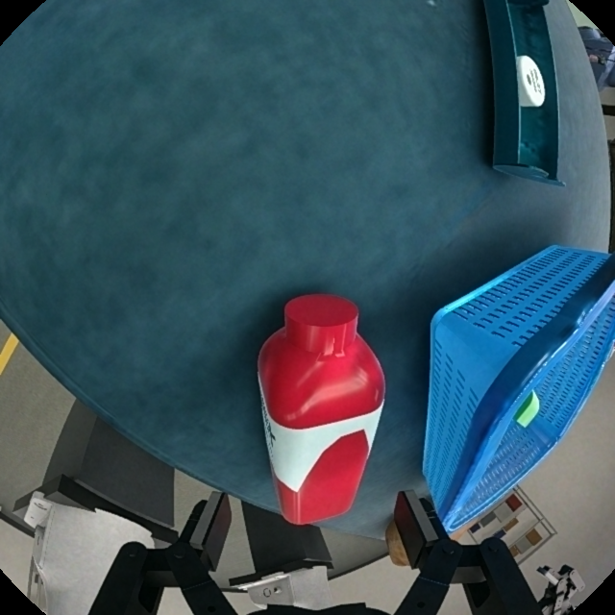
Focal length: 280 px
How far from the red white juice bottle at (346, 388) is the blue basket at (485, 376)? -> ~7.8 cm.
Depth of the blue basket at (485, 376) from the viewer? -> ~12.4 cm.
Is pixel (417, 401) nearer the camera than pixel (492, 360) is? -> Nope.
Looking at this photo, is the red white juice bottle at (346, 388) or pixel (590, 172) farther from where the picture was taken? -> Pixel (590, 172).
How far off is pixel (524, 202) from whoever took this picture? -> ~18.0 cm.
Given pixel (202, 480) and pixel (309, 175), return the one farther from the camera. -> Pixel (202, 480).
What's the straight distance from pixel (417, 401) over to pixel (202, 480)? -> ~21.5 cm.
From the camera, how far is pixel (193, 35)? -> ~8.0 cm.
